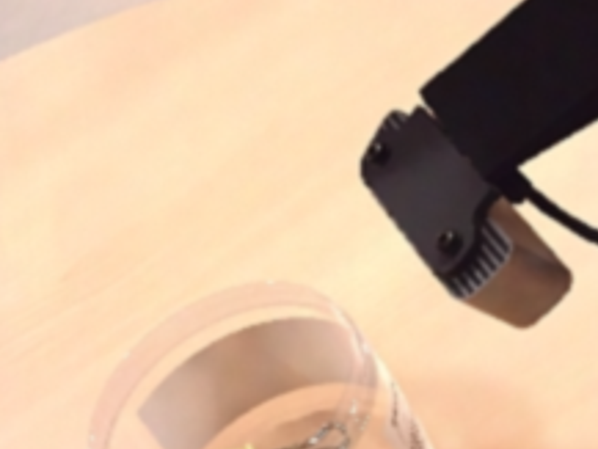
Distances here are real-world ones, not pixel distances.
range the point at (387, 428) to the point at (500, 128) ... 15.9 cm.
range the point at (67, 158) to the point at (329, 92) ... 13.3 cm.
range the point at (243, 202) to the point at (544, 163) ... 13.4 cm.
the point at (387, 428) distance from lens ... 58.3 cm.
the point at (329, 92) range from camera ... 80.4 cm.
